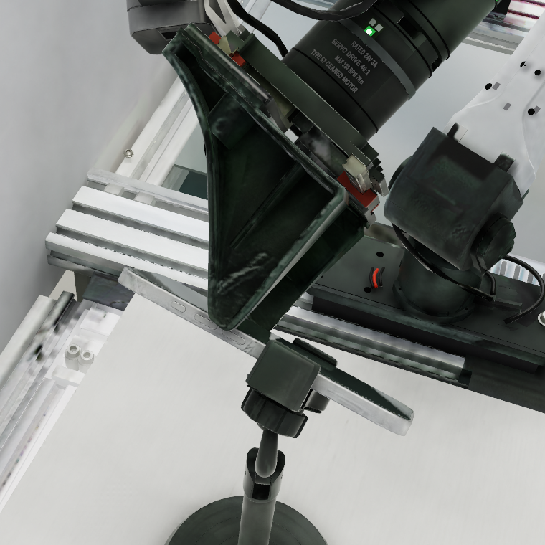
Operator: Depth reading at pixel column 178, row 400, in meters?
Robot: Along the camera's viewing axis, pixel column 178, row 400 is 0.681 meters out.
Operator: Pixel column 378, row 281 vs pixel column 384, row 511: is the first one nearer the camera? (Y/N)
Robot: N
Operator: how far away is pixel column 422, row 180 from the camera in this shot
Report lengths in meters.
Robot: From where the picture was taken, pixel column 422, row 180 is about 0.631 meters away.
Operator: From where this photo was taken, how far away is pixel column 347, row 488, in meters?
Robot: In camera coordinates, pixel column 347, row 488 has a depth of 0.645 meters.
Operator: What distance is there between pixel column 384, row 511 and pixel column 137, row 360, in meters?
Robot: The distance from pixel column 384, row 511 to pixel column 137, row 360 is 0.209 meters.
